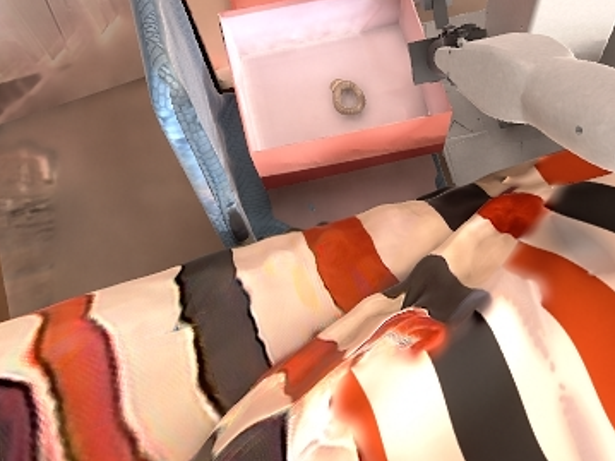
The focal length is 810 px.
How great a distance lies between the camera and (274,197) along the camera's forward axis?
145.6cm

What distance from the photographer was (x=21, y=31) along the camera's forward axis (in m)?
1.869

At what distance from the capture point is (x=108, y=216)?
1.955 m

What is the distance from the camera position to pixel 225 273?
3.958 feet

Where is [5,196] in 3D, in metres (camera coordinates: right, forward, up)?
(-0.768, 1.998, 0.088)

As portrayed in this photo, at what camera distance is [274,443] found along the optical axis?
1007 mm

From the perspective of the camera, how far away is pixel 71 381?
3.689 feet

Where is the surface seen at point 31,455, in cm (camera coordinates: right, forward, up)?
(-38.2, 107.8, -31.2)

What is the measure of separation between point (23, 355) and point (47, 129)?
107.8 centimetres

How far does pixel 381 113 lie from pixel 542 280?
17.86 inches

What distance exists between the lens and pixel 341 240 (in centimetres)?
122.9

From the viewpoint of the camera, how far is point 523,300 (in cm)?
112.6

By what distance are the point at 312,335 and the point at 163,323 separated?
21.8 cm

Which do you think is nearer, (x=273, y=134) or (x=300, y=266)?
(x=300, y=266)

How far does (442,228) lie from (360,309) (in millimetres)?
197

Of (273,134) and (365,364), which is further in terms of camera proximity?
(273,134)
